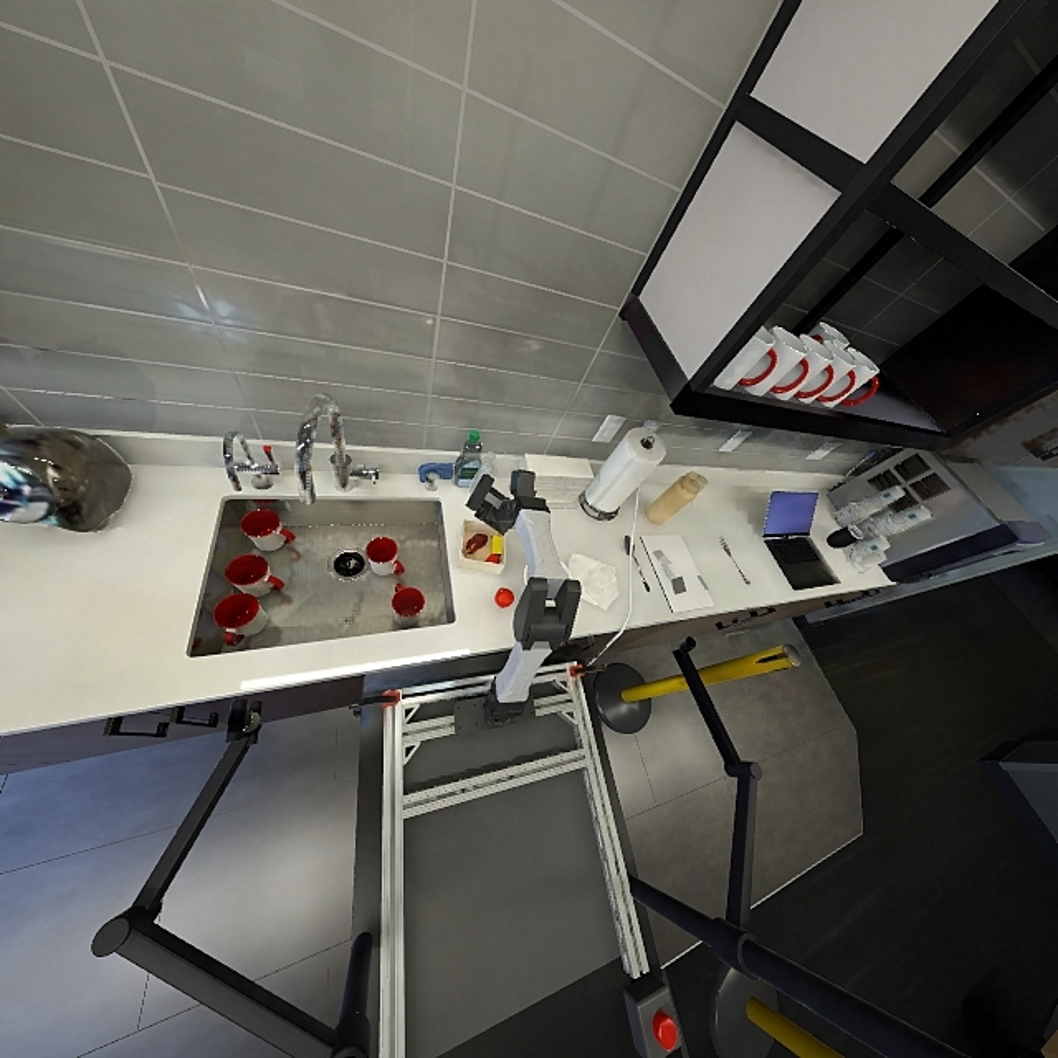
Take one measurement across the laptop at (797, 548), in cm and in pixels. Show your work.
Actual span ≈ 43.3 cm
Edge pixels: (783, 491), (808, 588)
Span in pixels = √((808 − 783)² + (588 − 491)²) = 100 px
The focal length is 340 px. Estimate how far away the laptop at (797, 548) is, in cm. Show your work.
Distance = focal length × actual span / span in pixels = 340 × 43.3 / 100 = 147.2 cm
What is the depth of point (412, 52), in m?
0.44
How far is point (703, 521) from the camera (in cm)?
148.6
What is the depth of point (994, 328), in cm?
96.6
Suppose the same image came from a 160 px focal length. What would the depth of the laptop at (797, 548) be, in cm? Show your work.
Distance = focal length × actual span / span in pixels = 160 × 43.3 / 100 = 69.3 cm
